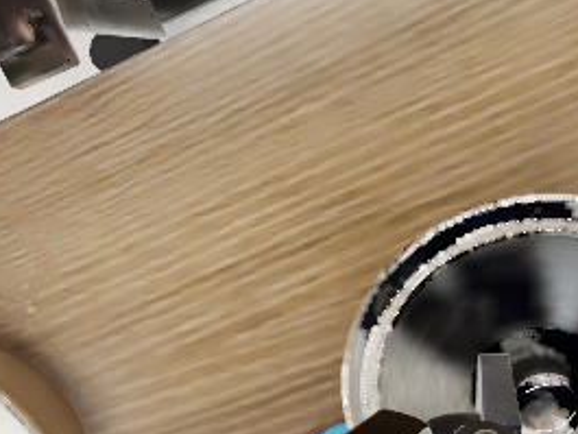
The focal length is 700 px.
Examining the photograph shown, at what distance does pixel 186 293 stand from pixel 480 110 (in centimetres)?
10.5

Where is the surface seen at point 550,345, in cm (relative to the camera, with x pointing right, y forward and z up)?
(6.3, 15.9, -3.1)

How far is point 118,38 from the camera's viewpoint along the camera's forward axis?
871mm

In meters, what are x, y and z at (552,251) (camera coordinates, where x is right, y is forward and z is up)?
(0.062, 0.157, -0.008)

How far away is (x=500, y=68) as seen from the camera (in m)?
0.194

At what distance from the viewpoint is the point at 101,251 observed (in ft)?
0.745

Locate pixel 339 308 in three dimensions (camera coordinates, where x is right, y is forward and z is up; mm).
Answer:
(16, 218, -29)

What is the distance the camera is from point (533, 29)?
0.191m

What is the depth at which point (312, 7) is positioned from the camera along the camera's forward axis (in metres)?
0.200

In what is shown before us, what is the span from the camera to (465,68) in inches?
7.71

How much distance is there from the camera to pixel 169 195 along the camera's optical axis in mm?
219

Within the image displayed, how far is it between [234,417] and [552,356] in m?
0.114

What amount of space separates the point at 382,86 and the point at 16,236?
0.400 ft

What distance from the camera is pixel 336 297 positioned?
0.217 m

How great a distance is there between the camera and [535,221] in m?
0.154
